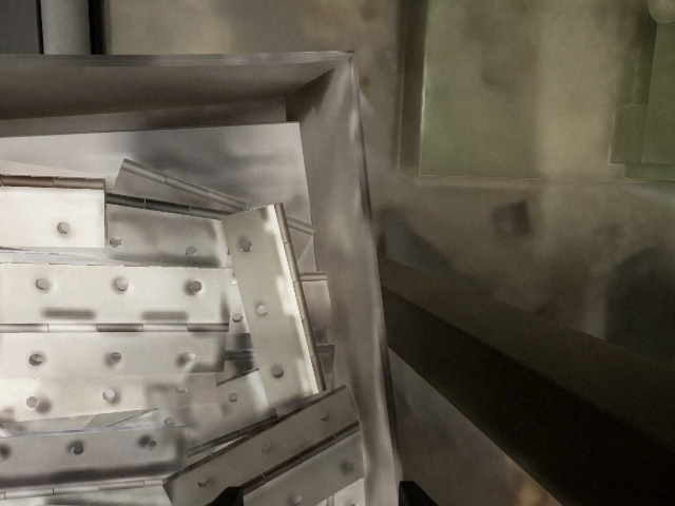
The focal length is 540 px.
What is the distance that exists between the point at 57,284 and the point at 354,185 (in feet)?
0.329

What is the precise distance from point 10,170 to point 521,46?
32.08 inches

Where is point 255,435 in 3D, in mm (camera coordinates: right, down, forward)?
(-29, 64, 189)

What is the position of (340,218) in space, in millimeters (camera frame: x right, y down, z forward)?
(1, -11, 169)

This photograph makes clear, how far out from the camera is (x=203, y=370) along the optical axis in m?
0.188

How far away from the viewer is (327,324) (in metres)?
0.212

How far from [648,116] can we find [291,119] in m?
0.740

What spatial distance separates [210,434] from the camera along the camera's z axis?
0.642 ft

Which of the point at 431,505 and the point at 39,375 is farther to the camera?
the point at 39,375

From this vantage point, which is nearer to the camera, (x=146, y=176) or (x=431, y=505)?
(x=431, y=505)

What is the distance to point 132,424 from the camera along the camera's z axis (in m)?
0.191

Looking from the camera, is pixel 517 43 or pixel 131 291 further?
pixel 517 43

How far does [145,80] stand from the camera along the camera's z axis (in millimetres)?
144

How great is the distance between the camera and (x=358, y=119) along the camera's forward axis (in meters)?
0.139

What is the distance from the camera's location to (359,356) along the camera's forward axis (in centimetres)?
18.3

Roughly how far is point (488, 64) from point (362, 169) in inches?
30.02

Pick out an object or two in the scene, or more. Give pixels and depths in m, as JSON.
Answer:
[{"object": "folded hinge", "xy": [269, 255], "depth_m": 0.189}]

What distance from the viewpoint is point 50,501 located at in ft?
0.605
